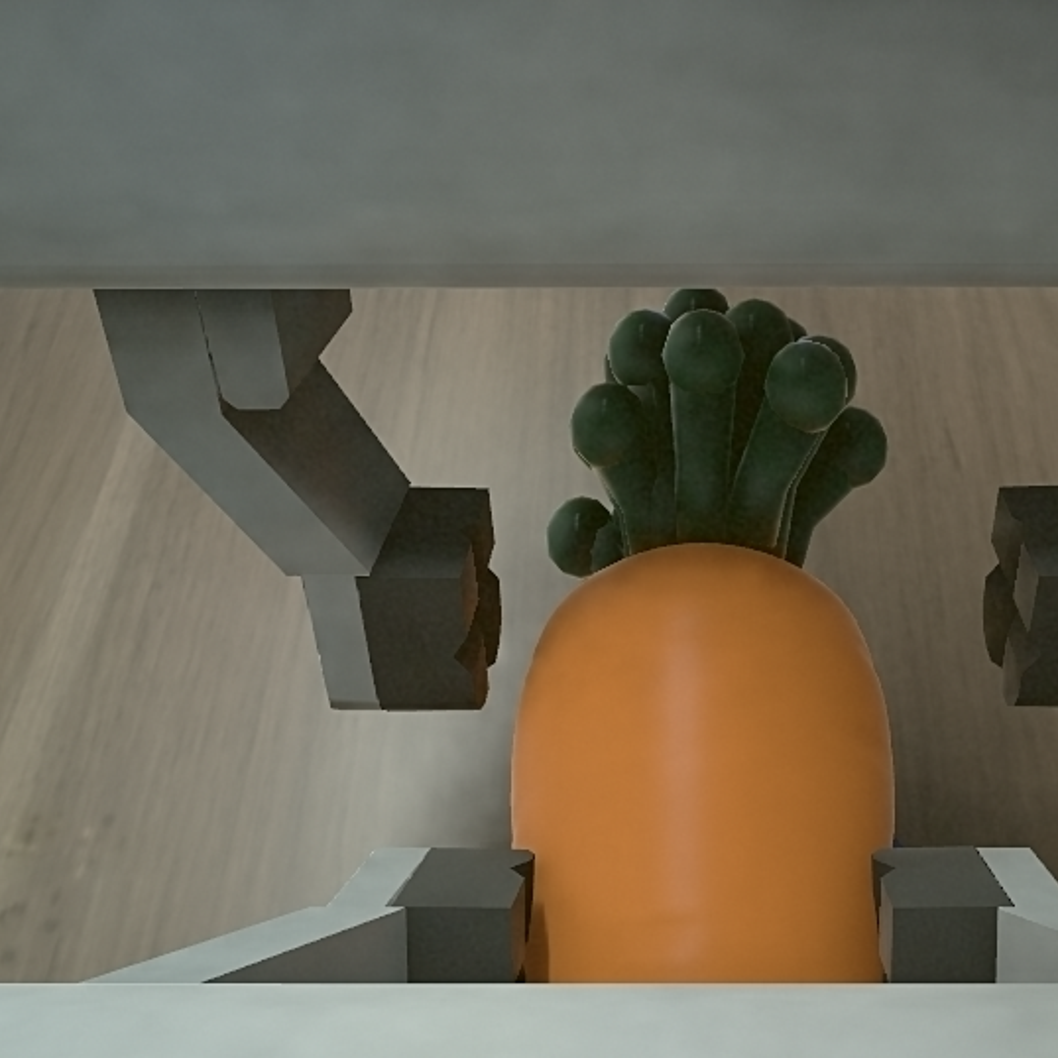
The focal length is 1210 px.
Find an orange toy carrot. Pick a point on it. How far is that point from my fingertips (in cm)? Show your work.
Where the fingertips would meet: at (703, 921), depth ≈ 11.3 cm
Orange toy carrot: at (742, 712), depth ≈ 10.4 cm
Ahead = object depth - fingertip depth = 10.4 - 11.3 = -0.9 cm
Right of the fingertips ≈ 0.3 cm
Down from the fingertips ≈ -2.1 cm
Total distance = √(ahead² + right² + down²) = √((-0.9)² + 0.3² + (-2.1)²) = 2.3 cm
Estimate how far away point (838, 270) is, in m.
0.087
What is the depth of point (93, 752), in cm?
27.4
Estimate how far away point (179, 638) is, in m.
0.291
